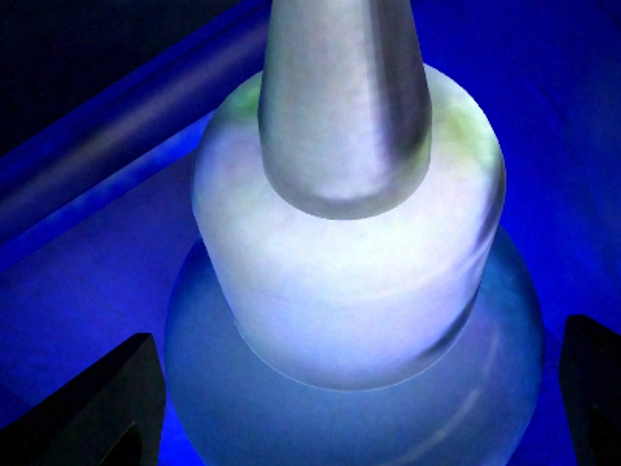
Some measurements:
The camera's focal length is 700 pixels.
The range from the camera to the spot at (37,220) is 3.2 inches.
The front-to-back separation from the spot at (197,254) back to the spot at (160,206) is 1.9 inches.
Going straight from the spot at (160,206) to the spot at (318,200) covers 3.5 inches.
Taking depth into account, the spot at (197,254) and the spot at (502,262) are 1.6 inches apart.
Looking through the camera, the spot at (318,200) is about 2.4 inches away.
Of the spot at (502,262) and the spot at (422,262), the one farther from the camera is the spot at (502,262).
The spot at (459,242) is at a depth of 2.5 inches.
